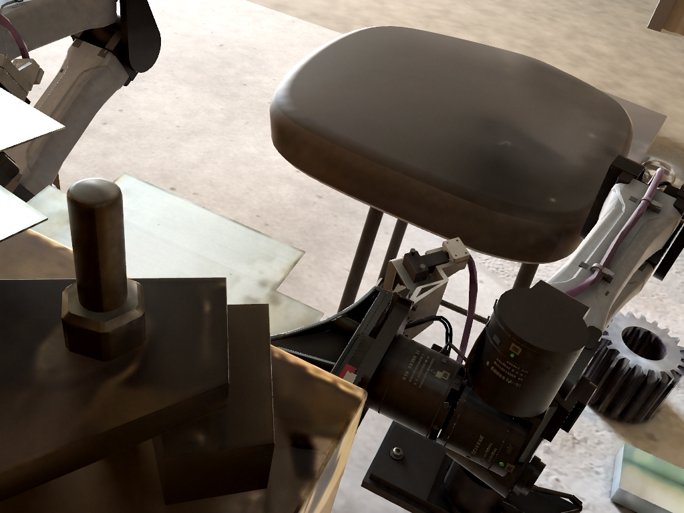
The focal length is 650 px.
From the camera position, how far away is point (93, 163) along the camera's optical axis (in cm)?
191.8

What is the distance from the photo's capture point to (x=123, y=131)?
6.829ft

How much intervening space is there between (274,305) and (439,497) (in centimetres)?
32.9

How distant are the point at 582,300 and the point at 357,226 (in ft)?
4.613

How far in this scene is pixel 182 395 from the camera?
20.6cm

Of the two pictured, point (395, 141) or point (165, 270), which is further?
point (395, 141)

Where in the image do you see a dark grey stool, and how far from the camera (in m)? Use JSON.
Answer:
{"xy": [426, 113], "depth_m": 0.859}

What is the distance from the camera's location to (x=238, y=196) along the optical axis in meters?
1.918

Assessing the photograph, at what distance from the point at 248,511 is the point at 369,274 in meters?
1.513

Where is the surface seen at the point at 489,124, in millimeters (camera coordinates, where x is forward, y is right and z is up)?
(864, 194, 174)

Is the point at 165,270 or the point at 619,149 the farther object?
the point at 619,149

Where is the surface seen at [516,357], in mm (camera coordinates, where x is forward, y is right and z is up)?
(382, 102, -59)

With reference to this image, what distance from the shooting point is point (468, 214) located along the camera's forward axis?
73.3 cm

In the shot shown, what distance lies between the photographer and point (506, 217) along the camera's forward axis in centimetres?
72.2

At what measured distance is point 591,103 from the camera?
3.218 ft

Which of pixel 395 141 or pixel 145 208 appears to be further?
pixel 395 141

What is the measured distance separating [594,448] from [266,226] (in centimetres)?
99.6

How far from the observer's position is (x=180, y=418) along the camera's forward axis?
0.690ft
